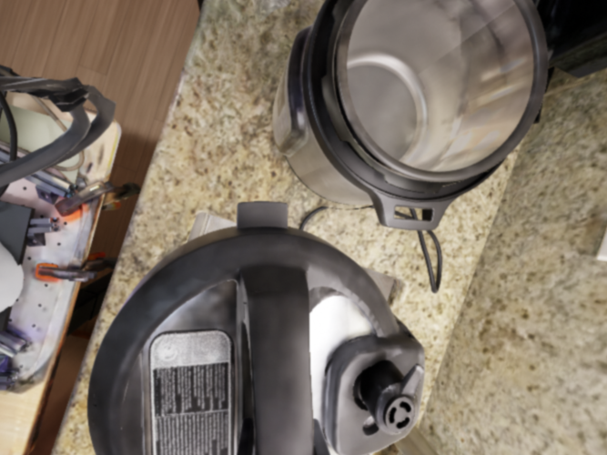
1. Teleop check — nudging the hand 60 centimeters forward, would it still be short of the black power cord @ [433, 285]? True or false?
false
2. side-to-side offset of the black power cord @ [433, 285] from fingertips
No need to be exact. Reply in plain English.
26 centimeters right or so.
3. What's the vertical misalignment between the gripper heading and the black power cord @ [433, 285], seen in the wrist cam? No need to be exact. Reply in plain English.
I'd say 4 centimeters up.
